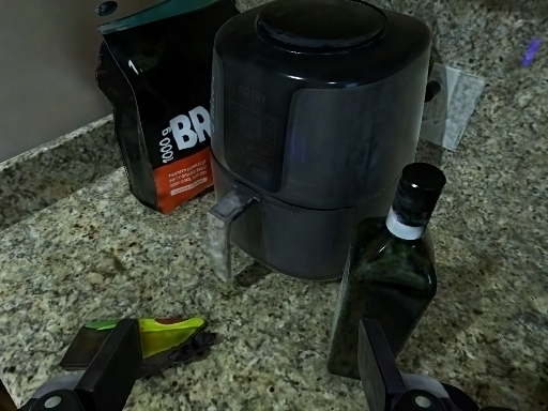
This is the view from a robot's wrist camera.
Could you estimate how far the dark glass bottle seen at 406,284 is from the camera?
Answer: 30.0 centimeters
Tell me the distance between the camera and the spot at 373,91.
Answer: 35.5 centimeters
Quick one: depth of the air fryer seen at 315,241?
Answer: 46.6 centimeters
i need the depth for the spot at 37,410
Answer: 9.6 centimeters
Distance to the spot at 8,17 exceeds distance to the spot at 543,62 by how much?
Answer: 9.7 centimeters
